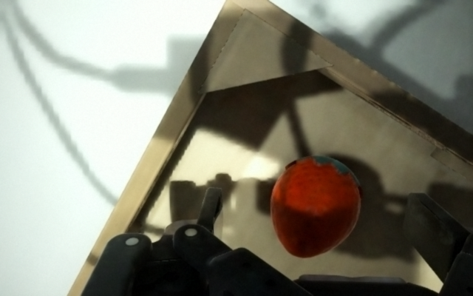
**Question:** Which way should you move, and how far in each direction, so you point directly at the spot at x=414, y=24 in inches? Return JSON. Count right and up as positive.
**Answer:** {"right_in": 2.0, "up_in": 3.2}

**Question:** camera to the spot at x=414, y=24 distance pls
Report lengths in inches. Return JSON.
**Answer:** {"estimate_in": 6.5}

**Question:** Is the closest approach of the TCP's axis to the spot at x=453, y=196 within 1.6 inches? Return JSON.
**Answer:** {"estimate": false}

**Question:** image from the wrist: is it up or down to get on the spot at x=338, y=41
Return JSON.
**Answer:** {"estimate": "up"}

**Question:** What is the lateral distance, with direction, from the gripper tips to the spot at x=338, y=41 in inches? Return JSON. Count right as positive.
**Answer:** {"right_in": 0.5}

